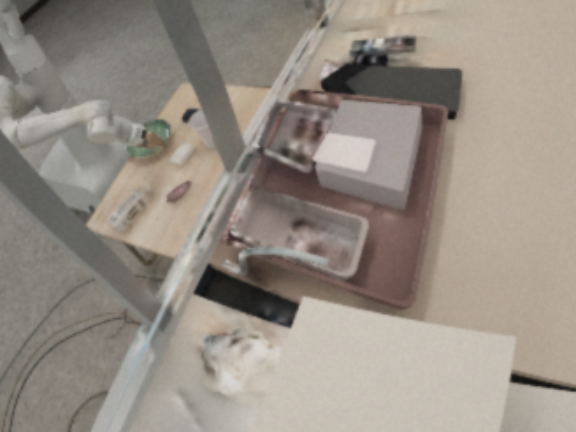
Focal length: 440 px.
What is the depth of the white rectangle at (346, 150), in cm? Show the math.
True size ≈ 11.3 cm
Edges: (319, 145), (372, 156)
Size in pixels = √((372 − 319)² + (156 − 145)²) = 54 px
Depth = focal length × true size / size in pixels = 440 × 11.3 / 54 = 92.1 cm
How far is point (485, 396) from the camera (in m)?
0.421
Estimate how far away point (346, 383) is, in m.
0.465
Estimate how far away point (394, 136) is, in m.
0.892
